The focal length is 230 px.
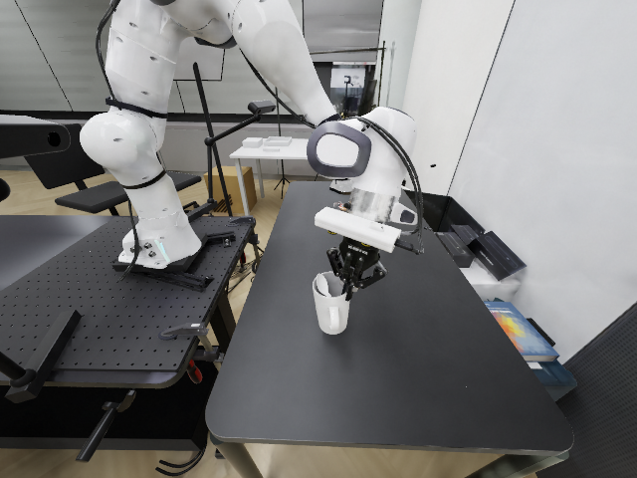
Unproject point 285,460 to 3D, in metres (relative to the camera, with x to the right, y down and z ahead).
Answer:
(-0.136, 0.904, 0.935)

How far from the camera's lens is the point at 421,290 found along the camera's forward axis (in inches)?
27.69

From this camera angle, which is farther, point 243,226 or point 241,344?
point 243,226

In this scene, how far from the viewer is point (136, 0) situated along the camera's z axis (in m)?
0.408

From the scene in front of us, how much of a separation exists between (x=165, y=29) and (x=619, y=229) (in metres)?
1.266

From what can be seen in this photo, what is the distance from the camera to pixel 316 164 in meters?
0.390

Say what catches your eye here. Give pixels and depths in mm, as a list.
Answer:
- black box (492, 253): 1013 mm

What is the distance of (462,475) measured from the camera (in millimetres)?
902

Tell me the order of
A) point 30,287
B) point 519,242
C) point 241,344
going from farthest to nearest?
point 519,242
point 30,287
point 241,344

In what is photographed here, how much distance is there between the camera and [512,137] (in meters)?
1.111

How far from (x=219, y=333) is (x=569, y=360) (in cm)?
126.3

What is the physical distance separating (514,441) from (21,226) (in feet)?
5.750

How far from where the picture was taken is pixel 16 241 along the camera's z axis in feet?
2.883

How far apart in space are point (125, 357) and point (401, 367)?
1.978ft

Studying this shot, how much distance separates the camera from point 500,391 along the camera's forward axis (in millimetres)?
472

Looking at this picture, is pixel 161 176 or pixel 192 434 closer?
pixel 161 176

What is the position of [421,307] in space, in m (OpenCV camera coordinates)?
(0.292, 0.194, 0.650)

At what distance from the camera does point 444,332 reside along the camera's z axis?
58.5 centimetres
